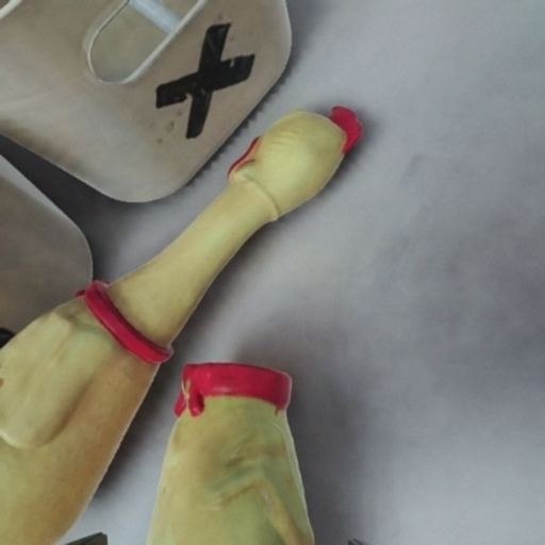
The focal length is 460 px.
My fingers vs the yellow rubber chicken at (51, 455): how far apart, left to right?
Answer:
7 centimetres to the left.
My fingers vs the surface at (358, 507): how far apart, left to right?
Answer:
5 centimetres to the right.
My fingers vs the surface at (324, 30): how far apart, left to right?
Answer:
5 centimetres to the right.
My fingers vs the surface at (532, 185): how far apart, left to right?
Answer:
15 centimetres to the right.
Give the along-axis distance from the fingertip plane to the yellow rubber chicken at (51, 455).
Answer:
Roughly 4 centimetres.
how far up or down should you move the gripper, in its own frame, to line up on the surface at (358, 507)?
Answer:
4 centimetres down.
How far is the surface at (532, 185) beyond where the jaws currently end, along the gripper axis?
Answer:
Roughly 12 centimetres.
